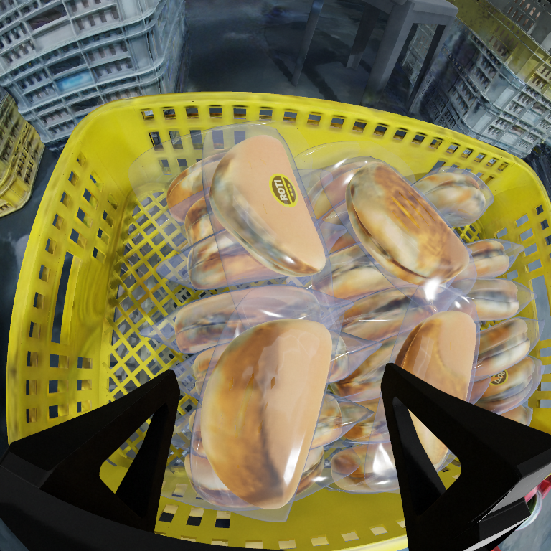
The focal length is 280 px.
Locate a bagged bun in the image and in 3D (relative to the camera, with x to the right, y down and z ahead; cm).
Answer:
(252,415), at (-1.5, 8.9, 16.6)

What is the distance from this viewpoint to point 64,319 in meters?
0.237

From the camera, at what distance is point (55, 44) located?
1.016ft

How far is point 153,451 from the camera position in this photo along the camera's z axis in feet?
0.282

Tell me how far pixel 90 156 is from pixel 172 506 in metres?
0.371

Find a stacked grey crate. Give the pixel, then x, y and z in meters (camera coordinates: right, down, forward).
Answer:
(457, 92), at (0.639, -0.644, 0.700)

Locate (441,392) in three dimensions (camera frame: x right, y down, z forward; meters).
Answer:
(0.052, 0.036, 0.072)

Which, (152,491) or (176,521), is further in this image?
(176,521)

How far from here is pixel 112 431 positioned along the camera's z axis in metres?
0.062

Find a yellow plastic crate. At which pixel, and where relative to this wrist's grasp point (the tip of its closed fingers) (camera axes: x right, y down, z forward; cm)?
[84, 336], offset (-21.2, 2.3, 14.6)

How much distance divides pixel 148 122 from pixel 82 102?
1.672ft

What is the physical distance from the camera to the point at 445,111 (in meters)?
0.790

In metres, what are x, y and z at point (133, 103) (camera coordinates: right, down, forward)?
(-0.149, -0.180, 0.233)

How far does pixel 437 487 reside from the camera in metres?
0.069

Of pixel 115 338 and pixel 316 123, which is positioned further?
pixel 115 338

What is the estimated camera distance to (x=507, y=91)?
0.502m

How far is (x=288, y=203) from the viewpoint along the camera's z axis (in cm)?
22.2

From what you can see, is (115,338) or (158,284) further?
(115,338)

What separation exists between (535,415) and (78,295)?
606 millimetres

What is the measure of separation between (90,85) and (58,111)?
14.3 centimetres
